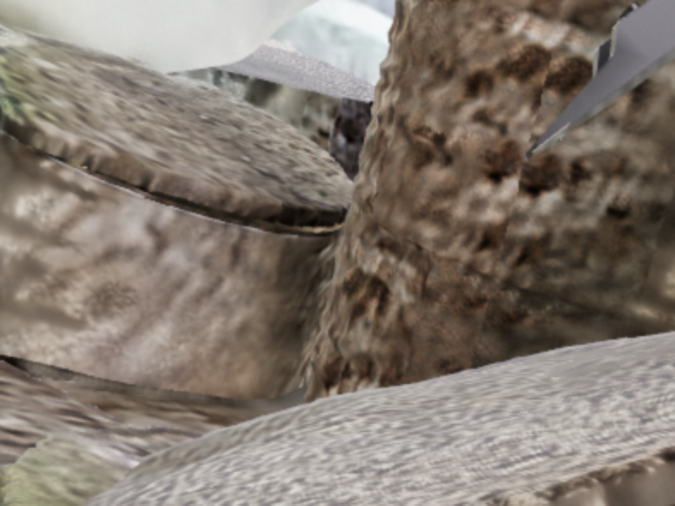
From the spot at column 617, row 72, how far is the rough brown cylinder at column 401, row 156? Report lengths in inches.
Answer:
About 8.0 in.
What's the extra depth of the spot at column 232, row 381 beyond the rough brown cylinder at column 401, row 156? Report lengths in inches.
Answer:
About 4.1 in.
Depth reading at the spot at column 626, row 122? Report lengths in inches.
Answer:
About 18.0 in.
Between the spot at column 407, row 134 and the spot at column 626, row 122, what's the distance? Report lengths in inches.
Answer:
About 3.4 in.
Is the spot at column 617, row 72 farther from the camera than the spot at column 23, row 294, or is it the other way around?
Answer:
The spot at column 23, row 294.
